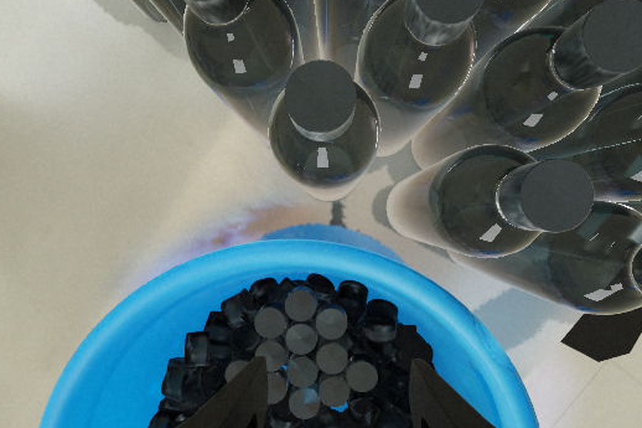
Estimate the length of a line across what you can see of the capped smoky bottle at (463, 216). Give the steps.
Actual size ≈ 5.6 cm
Opposite edges: (460, 151), (465, 255)
Size in pixels = √((465 − 460)² + (255 − 151)²) = 104 px
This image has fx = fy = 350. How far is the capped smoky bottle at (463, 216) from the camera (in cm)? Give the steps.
Distance from the camera = focal length × actual size / size in pixels = 350 × 5.6 / 104 = 18.8 cm
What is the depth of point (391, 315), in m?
0.32
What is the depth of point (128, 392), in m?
0.28
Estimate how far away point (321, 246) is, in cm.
22.5
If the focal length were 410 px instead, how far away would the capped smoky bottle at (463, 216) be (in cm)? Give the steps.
Distance from the camera = focal length × actual size / size in pixels = 410 × 5.6 / 104 = 22.1 cm
